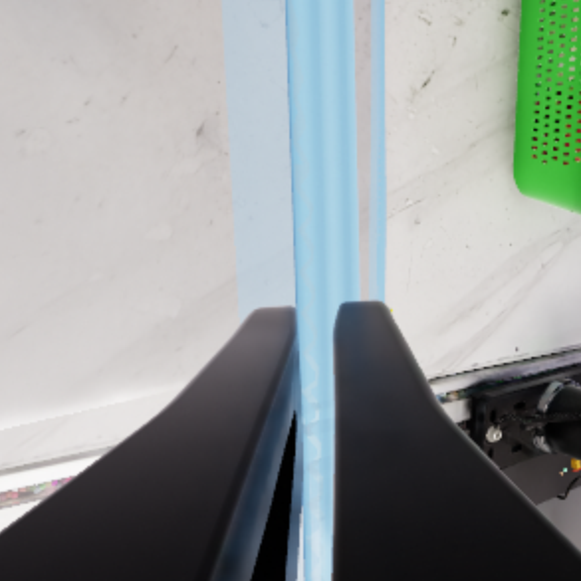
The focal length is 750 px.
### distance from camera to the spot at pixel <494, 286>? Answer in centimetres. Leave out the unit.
63.4

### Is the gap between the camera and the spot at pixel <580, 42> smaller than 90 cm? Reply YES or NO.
YES

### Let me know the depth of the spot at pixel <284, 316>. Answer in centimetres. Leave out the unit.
8.9

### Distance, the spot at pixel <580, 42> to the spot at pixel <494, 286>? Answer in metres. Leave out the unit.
0.209

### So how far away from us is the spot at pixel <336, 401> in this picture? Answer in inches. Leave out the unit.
2.5

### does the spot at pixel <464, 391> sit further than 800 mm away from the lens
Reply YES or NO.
NO

